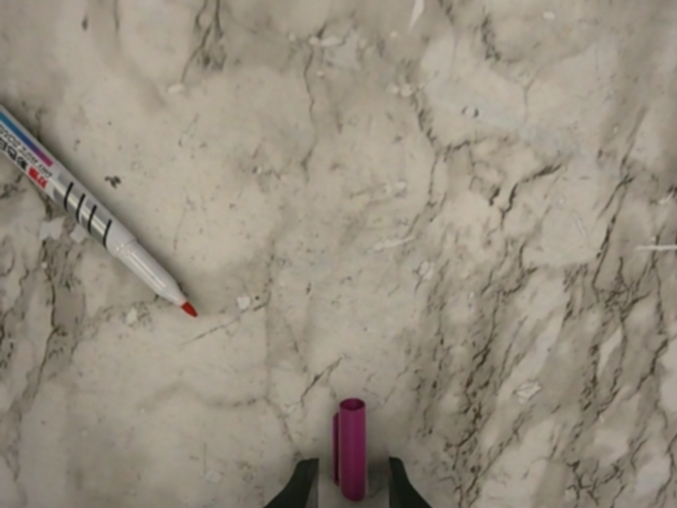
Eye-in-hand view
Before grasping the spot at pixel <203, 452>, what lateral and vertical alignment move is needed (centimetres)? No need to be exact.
7 centimeters to the left, 1 centimeter up
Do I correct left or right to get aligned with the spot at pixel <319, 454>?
Left
